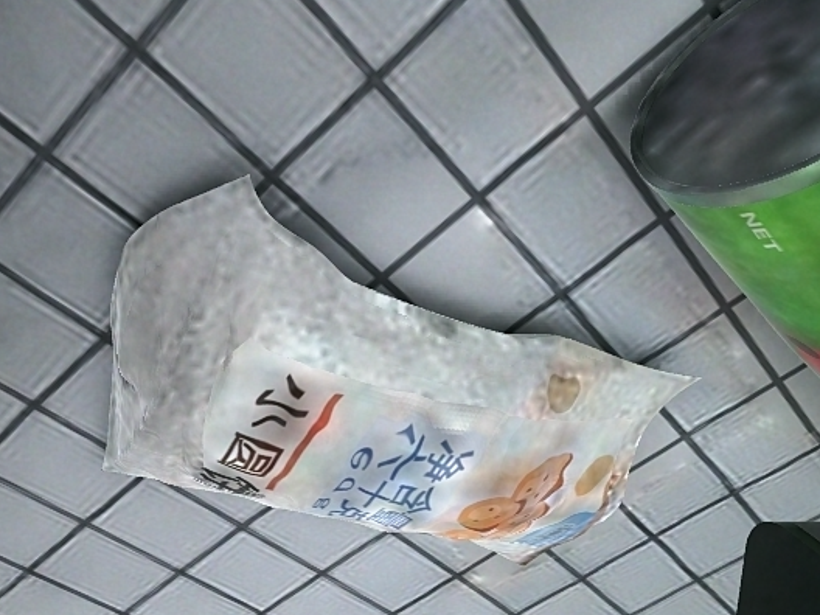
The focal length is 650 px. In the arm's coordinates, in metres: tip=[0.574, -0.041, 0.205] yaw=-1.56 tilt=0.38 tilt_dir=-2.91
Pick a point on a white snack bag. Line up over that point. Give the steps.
White snack bag: pixel (269, 359)
Going straight down, the gripper lands at: (291, 168)
Gap right in the image ~ -0.008 m
Gap up in the image ~ -0.042 m
Image right, in the arm's axes = (cos(yaw), sin(yaw)) = (cos(-1.56), sin(-1.56)) = (0.011, -1.000)
Image up, in the arm's axes = (-sin(yaw), cos(yaw)) = (1.000, 0.011)
Move = gap right * image right + gap up * image up = -0.008 * (0.011, -1.000) + (-0.042) * (1.000, 0.011) = (-0.042, 0.008) m
New position = tip + move = (0.574, -0.041) + (-0.042, 0.008) = (0.532, -0.033) m
Distance to move = sqrt((-0.042)**2 + 0.008**2) = 0.043 m
Lined up already (within 0.02 m)? 0.043 >= 0.02, so no
